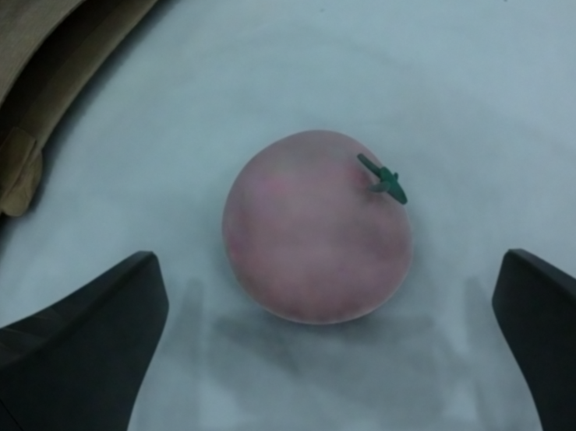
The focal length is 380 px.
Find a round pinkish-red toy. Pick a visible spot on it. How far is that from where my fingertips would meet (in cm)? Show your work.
Where the fingertips would meet: pixel (334, 281), depth ≈ 10.7 cm
Round pinkish-red toy: pixel (344, 250), depth ≈ 9.5 cm
Ahead = object depth − fingertip depth = 9.5 − 10.7 = -1.2 cm
Right of the fingertips ≈ 0.2 cm
Down from the fingertips ≈ -1.0 cm
Total distance = √(ahead² + right² + down²) = √((-1.2)² + 0.2² + (-1.0)²) = 1.6 cm
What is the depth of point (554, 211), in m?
0.155
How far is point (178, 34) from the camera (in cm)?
19.8
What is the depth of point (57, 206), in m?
0.155
